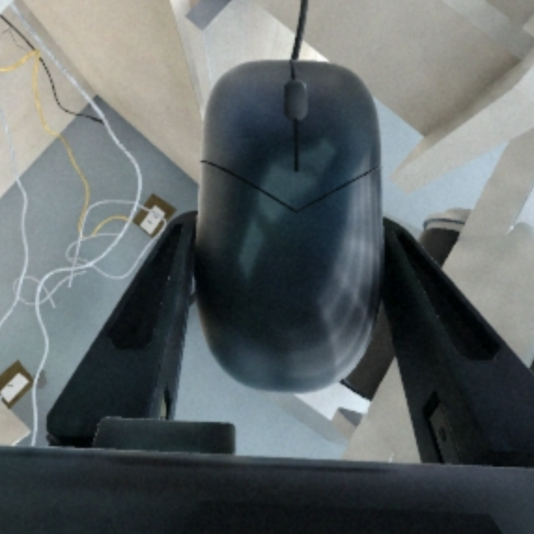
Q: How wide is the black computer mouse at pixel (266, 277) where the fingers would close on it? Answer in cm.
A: Roughly 4.8 cm.
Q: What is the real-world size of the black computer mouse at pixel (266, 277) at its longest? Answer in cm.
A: 9.4 cm end to end.
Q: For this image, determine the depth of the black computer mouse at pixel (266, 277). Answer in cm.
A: Maybe 9.9 cm.
